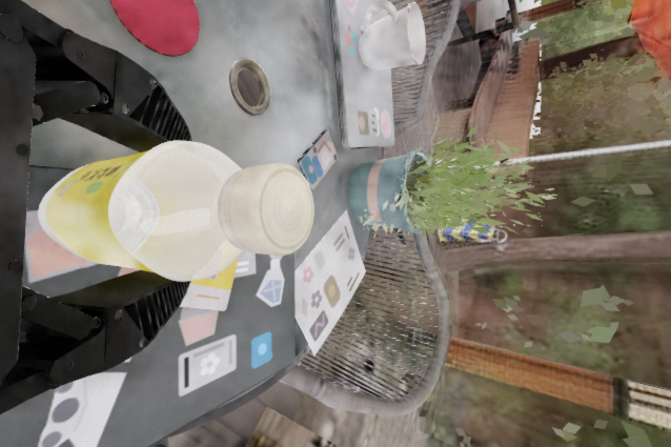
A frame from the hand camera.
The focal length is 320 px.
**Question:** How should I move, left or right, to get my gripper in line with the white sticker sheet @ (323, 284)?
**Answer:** Right.

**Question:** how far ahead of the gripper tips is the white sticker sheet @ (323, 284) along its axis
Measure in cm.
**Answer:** 35.3 cm.

